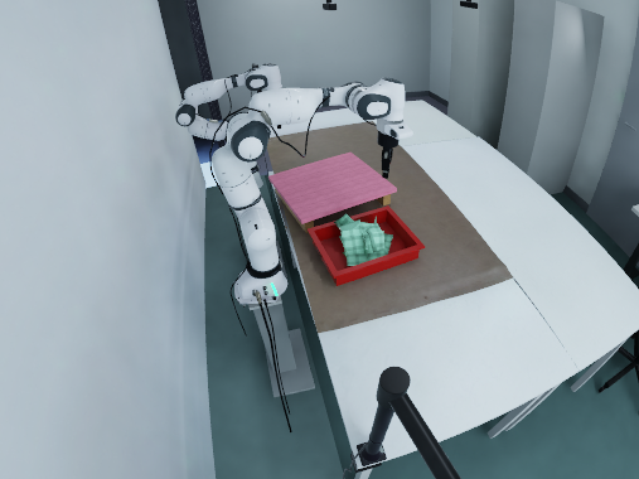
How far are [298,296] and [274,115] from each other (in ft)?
4.812

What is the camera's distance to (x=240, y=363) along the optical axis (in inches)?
72.38

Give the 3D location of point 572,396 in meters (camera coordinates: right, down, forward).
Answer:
(1.472, 0.869, 1.460)

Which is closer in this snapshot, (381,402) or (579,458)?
(381,402)

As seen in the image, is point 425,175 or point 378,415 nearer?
point 378,415

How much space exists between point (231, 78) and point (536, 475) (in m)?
2.558

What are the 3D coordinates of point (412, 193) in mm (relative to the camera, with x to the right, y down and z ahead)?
(470, -231, 1682)

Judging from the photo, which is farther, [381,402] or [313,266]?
[313,266]

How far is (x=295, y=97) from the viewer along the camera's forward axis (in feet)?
3.007

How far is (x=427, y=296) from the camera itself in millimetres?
1190

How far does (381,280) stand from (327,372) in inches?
30.93

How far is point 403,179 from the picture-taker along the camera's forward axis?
70.25 inches

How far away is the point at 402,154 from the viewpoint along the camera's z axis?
1.986 m

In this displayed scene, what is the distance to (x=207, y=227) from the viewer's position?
2825 mm

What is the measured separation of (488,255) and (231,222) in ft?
6.957

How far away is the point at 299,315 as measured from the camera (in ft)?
6.825

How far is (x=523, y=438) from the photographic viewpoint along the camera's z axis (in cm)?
135.3

